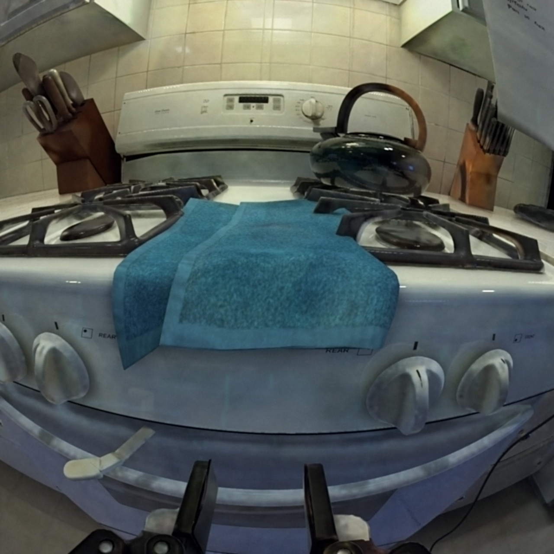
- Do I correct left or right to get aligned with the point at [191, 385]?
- Confirmed: left.
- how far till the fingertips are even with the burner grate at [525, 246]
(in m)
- Around 0.142m forward.
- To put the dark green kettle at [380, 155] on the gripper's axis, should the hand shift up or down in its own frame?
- Move the gripper up.
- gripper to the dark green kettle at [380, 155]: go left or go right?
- Right.
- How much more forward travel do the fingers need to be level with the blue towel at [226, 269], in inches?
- Approximately 2.4in.
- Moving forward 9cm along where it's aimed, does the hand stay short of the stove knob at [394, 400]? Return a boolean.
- False
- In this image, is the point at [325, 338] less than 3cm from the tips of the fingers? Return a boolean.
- False
